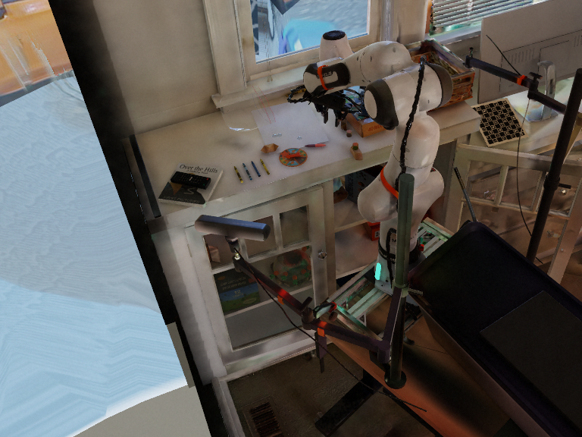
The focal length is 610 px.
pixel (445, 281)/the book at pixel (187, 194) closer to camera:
pixel (445, 281)
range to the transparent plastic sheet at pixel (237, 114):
221 cm
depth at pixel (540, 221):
172 cm
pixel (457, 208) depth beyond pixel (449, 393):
75 cm
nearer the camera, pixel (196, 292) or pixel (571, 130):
pixel (571, 130)
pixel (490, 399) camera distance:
165 cm
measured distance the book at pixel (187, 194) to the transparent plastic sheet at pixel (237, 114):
41 cm
